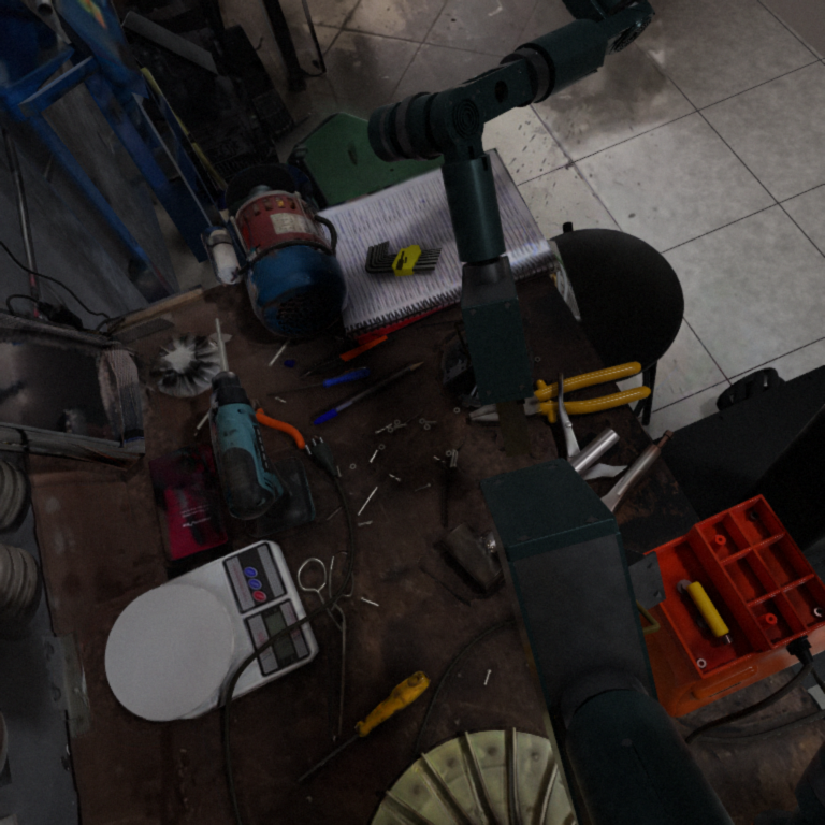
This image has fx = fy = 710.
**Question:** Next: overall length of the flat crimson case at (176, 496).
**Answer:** about 5.3 inches

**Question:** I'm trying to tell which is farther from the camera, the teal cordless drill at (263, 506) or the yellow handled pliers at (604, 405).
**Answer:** the yellow handled pliers

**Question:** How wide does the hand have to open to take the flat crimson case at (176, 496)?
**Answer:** about 2.9 inches

